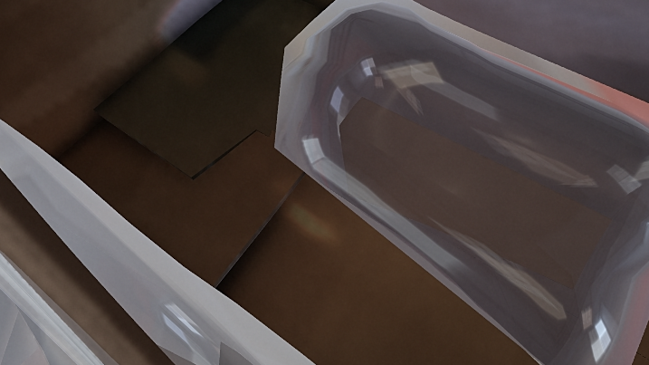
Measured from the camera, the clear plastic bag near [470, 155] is 7 cm away.
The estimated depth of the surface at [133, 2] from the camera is 13 cm.
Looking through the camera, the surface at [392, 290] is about 9 cm away.
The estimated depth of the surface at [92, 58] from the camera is 13 cm.
